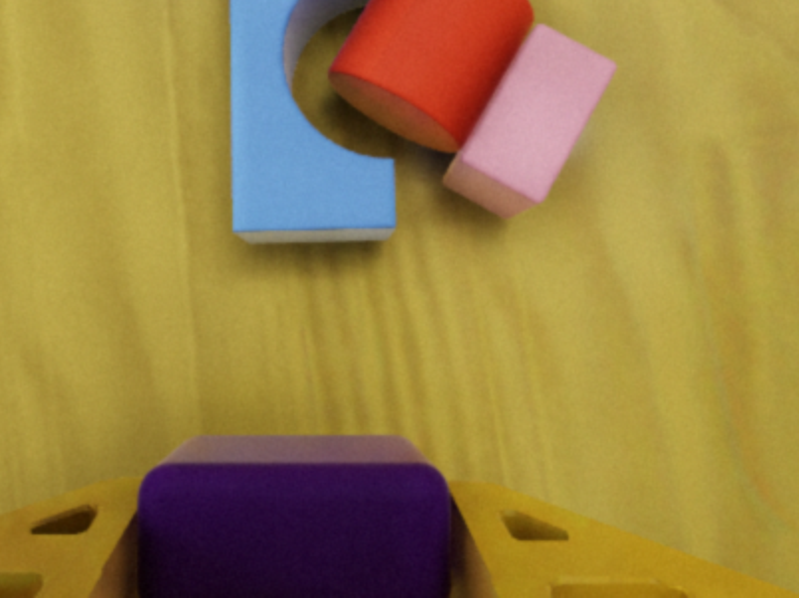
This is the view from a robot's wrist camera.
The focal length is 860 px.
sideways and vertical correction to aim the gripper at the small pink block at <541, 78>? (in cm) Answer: 4.0 cm to the right and 2.6 cm up to line up with the small pink block at <541, 78>.
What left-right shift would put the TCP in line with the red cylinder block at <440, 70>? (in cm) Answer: Close to 2.3 cm to the right.
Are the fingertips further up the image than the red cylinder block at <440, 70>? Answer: No.
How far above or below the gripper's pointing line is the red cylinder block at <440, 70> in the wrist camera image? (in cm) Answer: Moving 2.7 cm up aligns it.
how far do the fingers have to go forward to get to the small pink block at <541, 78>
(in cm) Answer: The small pink block at <541, 78>: 7.1 cm.
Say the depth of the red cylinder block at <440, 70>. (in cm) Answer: Its depth is about 14.6 cm.
